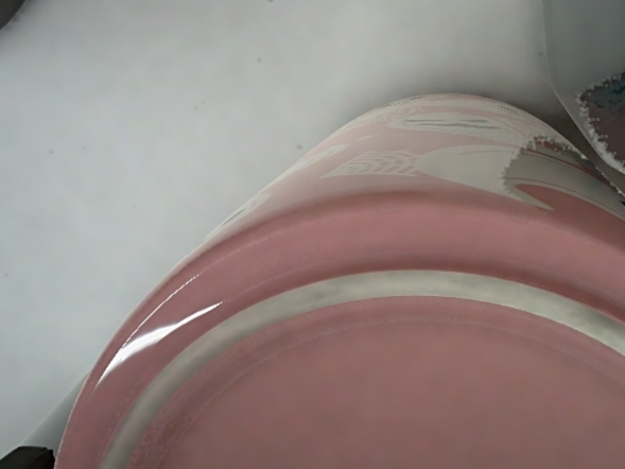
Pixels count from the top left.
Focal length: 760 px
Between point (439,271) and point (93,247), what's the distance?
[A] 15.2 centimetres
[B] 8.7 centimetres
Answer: A
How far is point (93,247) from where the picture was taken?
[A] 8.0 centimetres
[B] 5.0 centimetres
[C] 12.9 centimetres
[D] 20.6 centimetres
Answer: D
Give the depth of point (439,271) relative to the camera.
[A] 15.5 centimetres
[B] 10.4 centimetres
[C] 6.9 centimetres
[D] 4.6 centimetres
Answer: C
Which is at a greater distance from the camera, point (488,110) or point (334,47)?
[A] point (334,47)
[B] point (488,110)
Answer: A
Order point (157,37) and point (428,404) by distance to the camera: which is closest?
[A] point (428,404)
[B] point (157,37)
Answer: A
